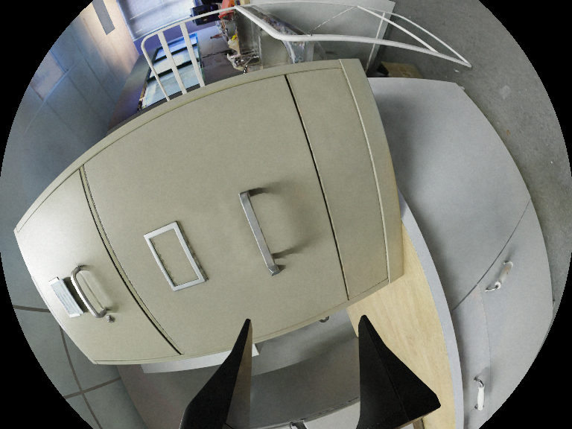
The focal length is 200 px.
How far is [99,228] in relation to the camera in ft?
0.63

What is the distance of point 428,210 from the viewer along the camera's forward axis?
322 millimetres

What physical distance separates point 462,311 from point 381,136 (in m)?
0.38

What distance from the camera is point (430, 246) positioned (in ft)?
0.98

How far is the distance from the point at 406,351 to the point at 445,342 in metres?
0.19

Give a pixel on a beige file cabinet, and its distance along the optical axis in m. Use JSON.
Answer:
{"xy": [283, 234], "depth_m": 0.250}

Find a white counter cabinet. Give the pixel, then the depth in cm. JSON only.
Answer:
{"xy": [495, 280], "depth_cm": 26.7}

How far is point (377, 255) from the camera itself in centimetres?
29.4

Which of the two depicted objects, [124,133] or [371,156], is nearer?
[124,133]

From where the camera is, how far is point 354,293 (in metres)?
0.30

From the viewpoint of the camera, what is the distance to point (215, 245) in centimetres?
23.4

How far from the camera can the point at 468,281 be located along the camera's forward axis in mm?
274

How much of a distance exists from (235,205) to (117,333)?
34.1cm

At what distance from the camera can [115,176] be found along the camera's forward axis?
18.7 centimetres

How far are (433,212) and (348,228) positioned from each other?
212mm

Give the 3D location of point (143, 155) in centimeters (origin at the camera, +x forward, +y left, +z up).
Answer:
(19.1, 17.4, 7.2)

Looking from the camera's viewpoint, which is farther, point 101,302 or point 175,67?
point 175,67

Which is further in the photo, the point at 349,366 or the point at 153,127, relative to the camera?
the point at 349,366

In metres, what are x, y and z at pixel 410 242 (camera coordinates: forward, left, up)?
(0.282, -0.206, -0.046)
